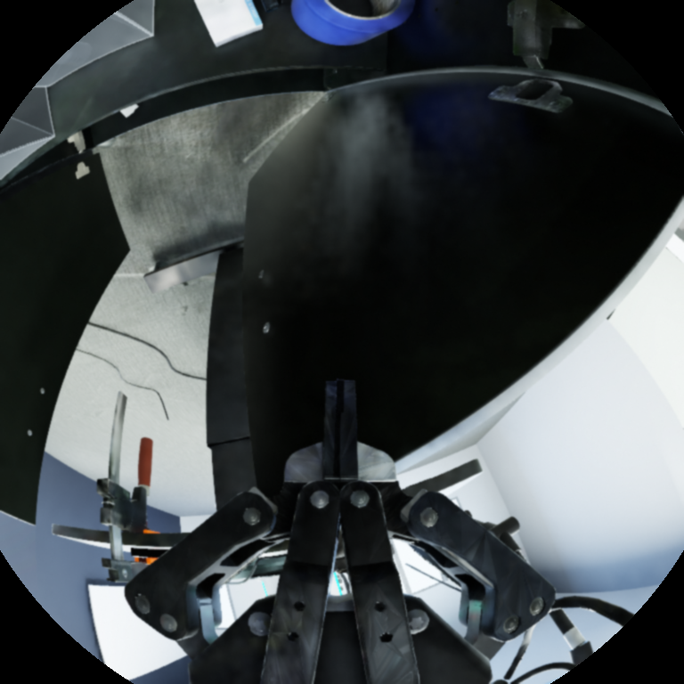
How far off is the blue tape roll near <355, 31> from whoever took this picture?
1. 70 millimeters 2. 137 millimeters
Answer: 2. 137 millimeters
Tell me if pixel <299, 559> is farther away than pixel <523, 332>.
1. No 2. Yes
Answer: 1. No
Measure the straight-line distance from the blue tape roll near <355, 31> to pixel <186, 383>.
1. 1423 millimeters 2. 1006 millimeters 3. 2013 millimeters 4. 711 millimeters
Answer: 1. 1423 millimeters
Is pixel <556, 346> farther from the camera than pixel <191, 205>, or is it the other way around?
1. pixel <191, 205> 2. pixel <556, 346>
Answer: 1. pixel <191, 205>
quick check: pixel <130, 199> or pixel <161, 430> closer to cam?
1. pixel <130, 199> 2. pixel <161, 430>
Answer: 1. pixel <130, 199>
